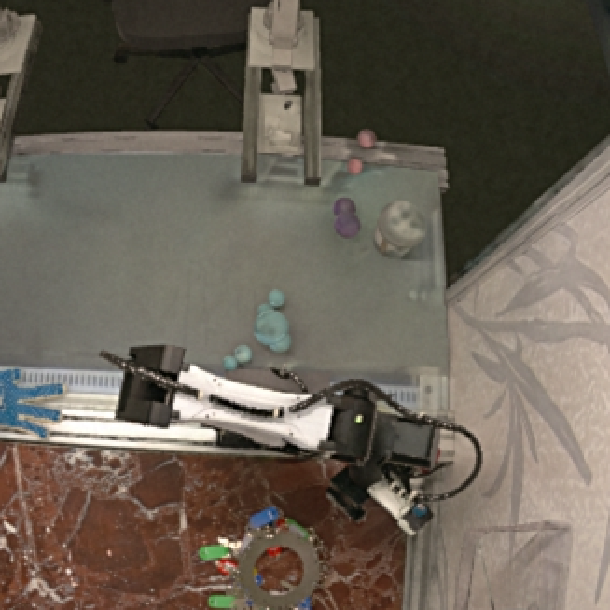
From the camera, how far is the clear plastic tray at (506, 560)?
about 649mm

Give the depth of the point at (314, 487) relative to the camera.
about 964mm

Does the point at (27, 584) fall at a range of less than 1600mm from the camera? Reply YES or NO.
YES

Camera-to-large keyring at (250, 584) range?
about 892mm

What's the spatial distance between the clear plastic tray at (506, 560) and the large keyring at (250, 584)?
about 444mm

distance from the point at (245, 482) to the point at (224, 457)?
about 54mm

